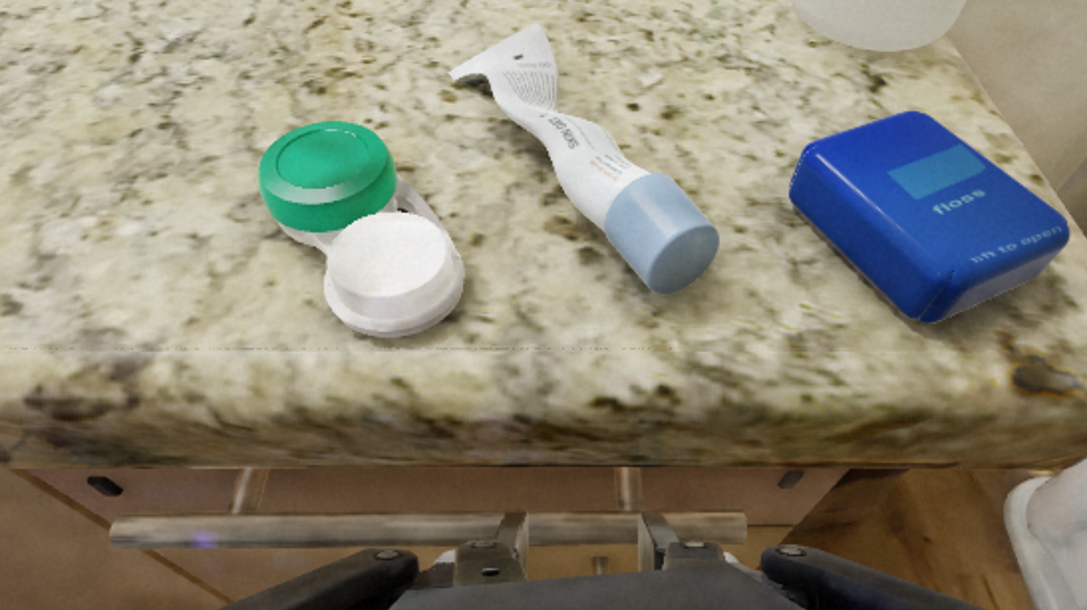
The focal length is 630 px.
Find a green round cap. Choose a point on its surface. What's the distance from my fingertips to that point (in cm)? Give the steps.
Where the fingertips would meet: pixel (583, 551), depth ≈ 17.8 cm
Green round cap: pixel (305, 189), depth ≈ 14.8 cm
Ahead = object depth - fingertip depth = 14.8 - 17.8 = -3.0 cm
Right of the fingertips ≈ -6.6 cm
Down from the fingertips ≈ -9.4 cm
Total distance = sqrt(ahead^2 + right^2 + down^2) = sqrt((-3.0)^2 + (-6.6)^2 + (-9.4)^2) = 11.9 cm
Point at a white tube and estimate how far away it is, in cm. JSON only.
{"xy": [521, 54], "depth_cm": 20.0}
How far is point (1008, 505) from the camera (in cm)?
99.6
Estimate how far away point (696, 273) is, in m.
0.149
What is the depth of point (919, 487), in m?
1.021
